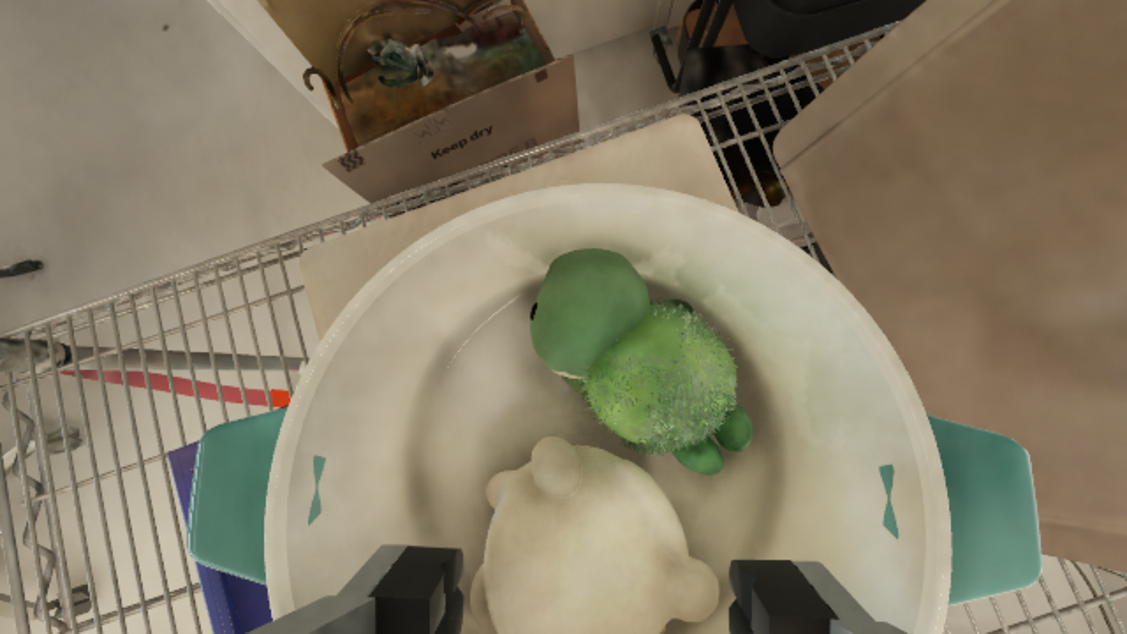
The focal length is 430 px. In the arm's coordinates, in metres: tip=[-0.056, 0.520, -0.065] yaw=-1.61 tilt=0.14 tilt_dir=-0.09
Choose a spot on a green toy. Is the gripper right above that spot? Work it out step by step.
Green toy: at (677, 361)
Spot straight below the gripper: (591, 533)
Gap right in the image: about 0.020 m
Gap up in the image: about 0.043 m
Image right, in the arm's axes = (cos(yaw), sin(yaw)) = (cos(-1.61), sin(-1.61)) = (-0.039, -0.999)
Image up, in the arm's axes = (-sin(yaw), cos(yaw)) = (0.999, -0.039)
Move = gap right * image right + gap up * image up = 0.020 * (-0.039, -0.999) + 0.043 * (0.999, -0.039) = (0.042, -0.022) m
Target = tip + move = (-0.056, 0.520) + (0.042, -0.022) = (-0.014, 0.498) m
Distance to move = sqrt(0.042^2 + (-0.022)^2) = 0.047 m
Lined up (within 0.02 m)? 0.047 >= 0.02, so no
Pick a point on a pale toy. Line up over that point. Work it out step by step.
Pale toy: at (560, 522)
Spot straight below the gripper: (591, 533)
Gap right in the image: about -0.008 m
Gap up in the image: about 0.002 m
Image right, in the arm's axes = (cos(yaw), sin(yaw)) = (cos(-1.61), sin(-1.61)) = (-0.039, -0.999)
Image up, in the arm's axes = (-sin(yaw), cos(yaw)) = (0.999, -0.039)
Move = gap right * image right + gap up * image up = -0.008 * (-0.039, -0.999) + 0.002 * (0.999, -0.039) = (0.002, 0.008) m
Target = tip + move = (-0.056, 0.520) + (0.002, 0.008) = (-0.054, 0.528) m
Distance to move = sqrt(0.002^2 + 0.008^2) = 0.008 m
Lined up before the move (within 0.02 m)? 0.008 < 0.02, so yes
